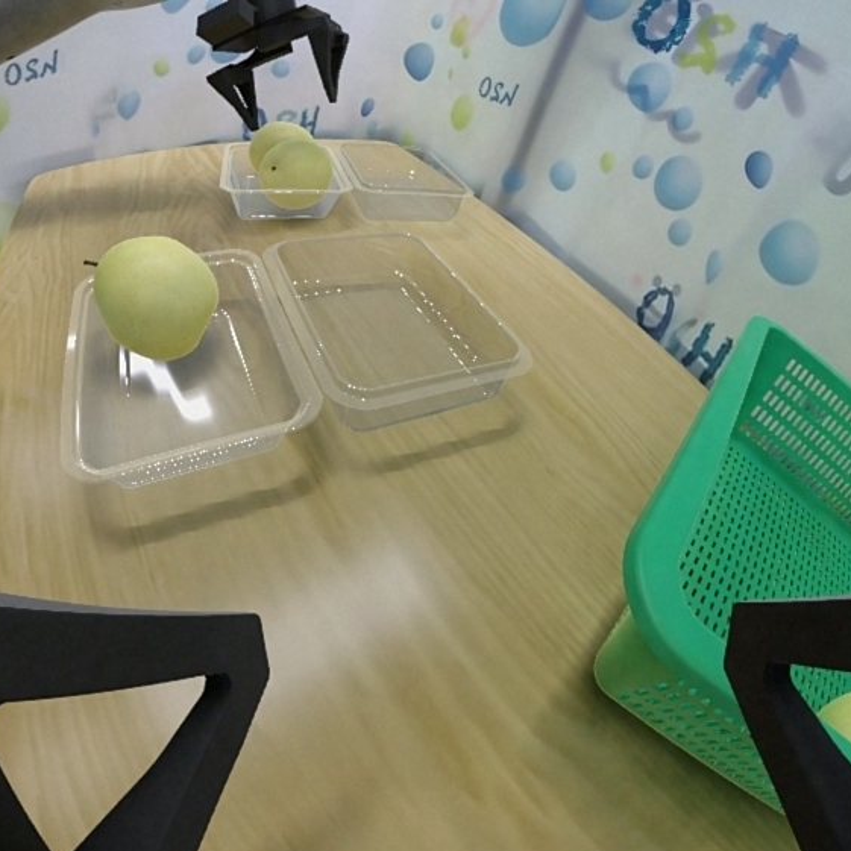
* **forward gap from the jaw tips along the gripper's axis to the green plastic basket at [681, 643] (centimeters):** 3.7
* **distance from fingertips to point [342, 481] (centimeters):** 18.6
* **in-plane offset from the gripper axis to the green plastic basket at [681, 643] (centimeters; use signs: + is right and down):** (5.2, 2.0)
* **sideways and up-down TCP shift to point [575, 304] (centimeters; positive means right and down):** (8.2, -15.2)
